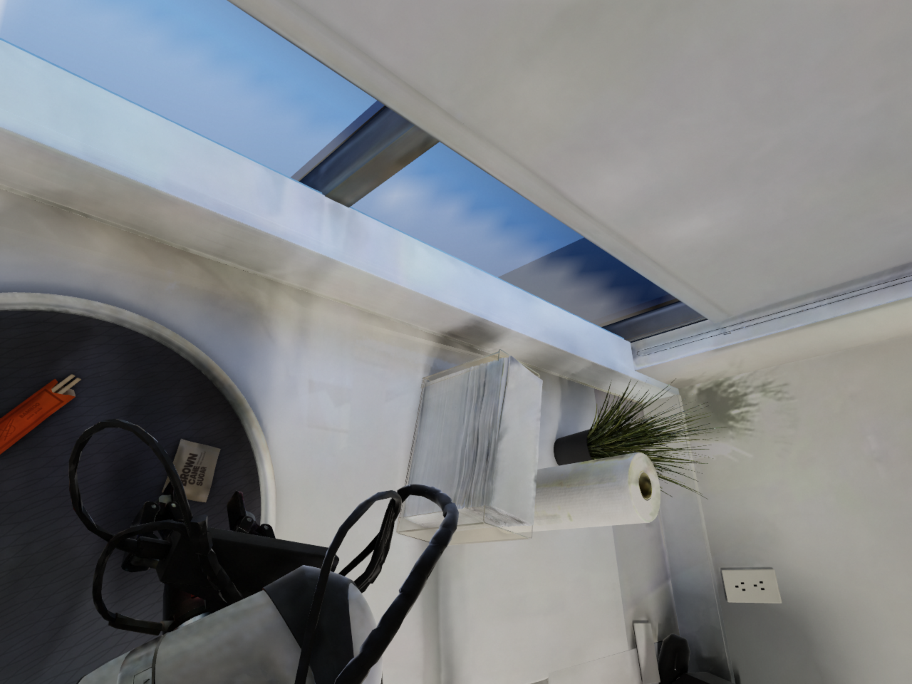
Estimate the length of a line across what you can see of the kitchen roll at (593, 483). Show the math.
Real span ~ 10.0 cm
Edge pixels: (592, 460), (597, 526)
Span in the image = sqrt((597 - 592)**2 + (526 - 460)**2) = 66 px
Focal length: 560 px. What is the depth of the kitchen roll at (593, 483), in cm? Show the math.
Distance = focal length * real span / span in the image = 560 * 10.0 / 66 = 84.8 cm
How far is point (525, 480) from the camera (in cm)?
80.5
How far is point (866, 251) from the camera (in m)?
0.956
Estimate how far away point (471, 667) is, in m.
0.865
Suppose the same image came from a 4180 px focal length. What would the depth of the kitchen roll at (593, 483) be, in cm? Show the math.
Distance = focal length * real span / span in the image = 4180 * 10.0 / 66 = 633.3 cm
